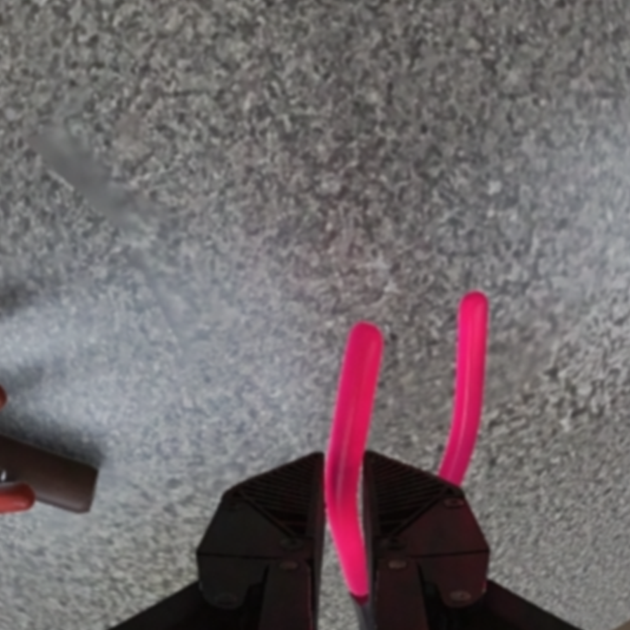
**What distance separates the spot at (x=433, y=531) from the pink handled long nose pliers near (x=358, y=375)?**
around 5.2 cm

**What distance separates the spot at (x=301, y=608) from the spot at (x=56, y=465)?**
around 20.4 cm

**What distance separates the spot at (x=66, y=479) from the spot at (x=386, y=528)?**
around 18.6 cm

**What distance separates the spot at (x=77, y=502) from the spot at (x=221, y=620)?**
around 18.8 cm

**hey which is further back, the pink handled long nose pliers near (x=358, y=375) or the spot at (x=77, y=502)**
the spot at (x=77, y=502)

